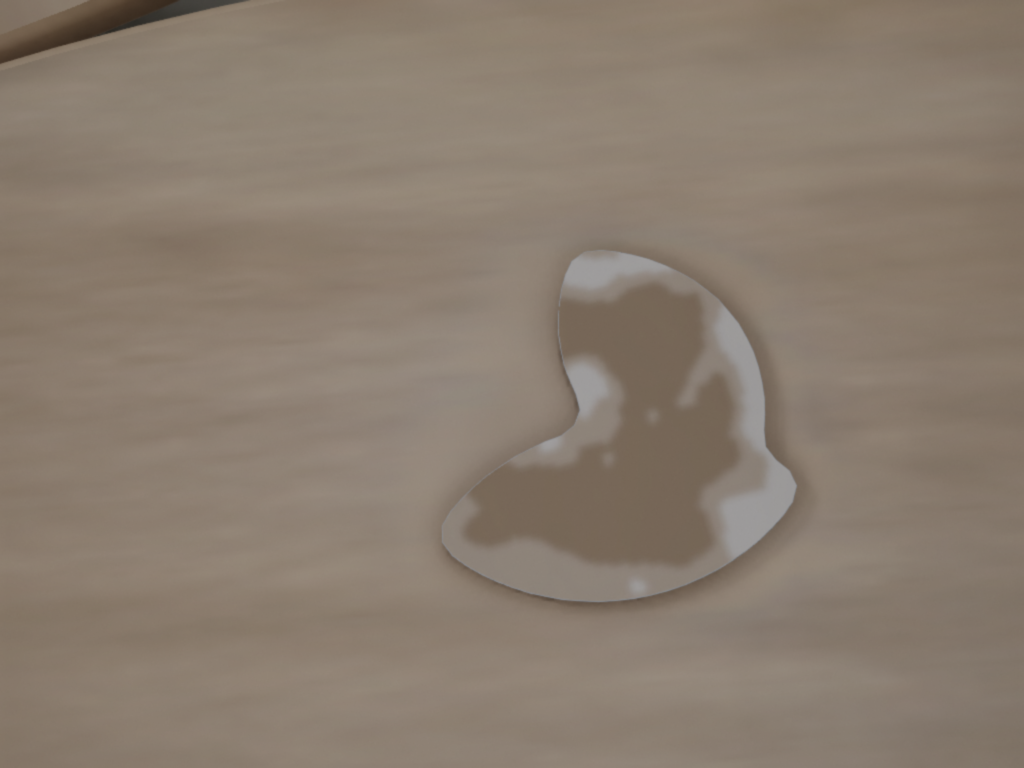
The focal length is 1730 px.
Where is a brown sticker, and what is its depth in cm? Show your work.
Pixel: (581, 525)
Edges: (575, 600), (720, 302)
Size in the image = sqrt((720 - 575)**2 + (600 - 302)**2) = 331 px
True size ~ 6.1 cm
Depth = focal length * true size / size in the image = 1730 * 6.1 / 331 = 31.9 cm
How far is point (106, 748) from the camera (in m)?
0.293
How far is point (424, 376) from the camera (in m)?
0.313
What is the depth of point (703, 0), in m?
0.338
